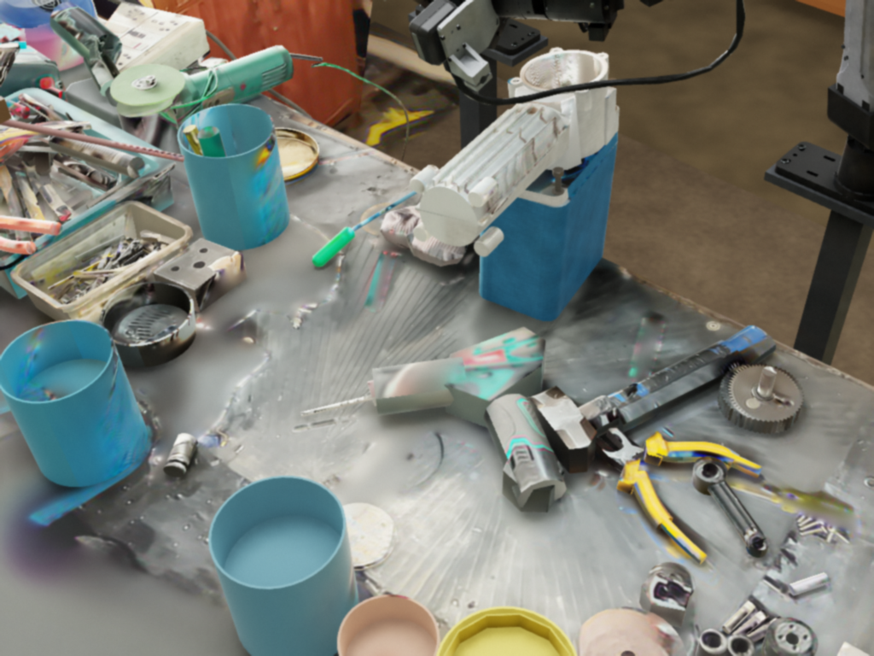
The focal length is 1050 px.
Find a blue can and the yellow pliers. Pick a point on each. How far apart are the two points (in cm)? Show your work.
Blue can: at (84, 381), depth ≈ 99.6 cm
Yellow pliers: at (627, 459), depth ≈ 97.5 cm
Gap across the image ≈ 51.4 cm
Depth gap = 99.6 − 97.5 = 2.1 cm
Total distance = √(gap across the image² + depth gap²) = √(51.4² + 2.1²) = 51.4 cm
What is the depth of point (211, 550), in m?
0.79
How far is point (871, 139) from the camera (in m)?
1.14
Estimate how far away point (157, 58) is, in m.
1.47
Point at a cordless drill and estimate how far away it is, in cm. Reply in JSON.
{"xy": [506, 362], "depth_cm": 102.9}
